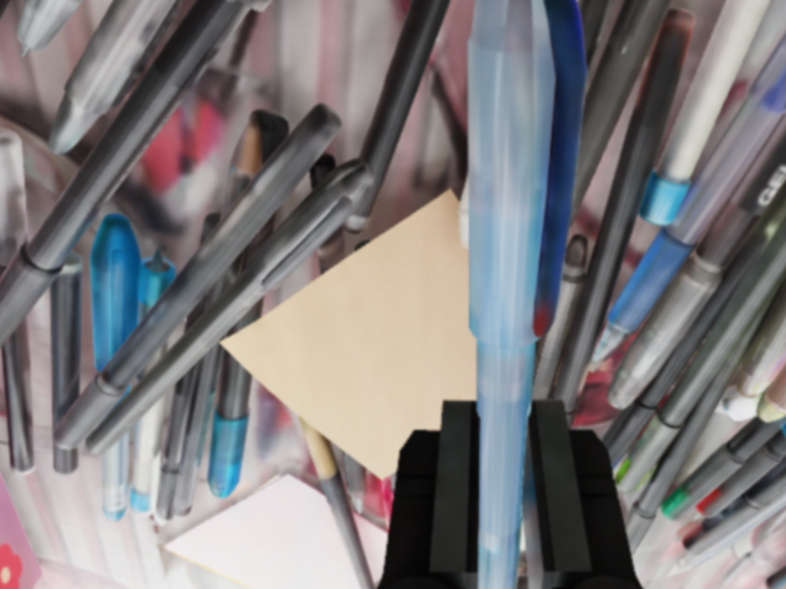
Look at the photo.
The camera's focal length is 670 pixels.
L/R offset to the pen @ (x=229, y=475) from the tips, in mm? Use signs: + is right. -96
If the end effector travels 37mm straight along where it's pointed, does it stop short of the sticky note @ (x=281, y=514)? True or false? True
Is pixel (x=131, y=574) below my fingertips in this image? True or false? True
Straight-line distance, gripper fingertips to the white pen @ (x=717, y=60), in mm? 108
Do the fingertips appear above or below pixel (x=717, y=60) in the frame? Below
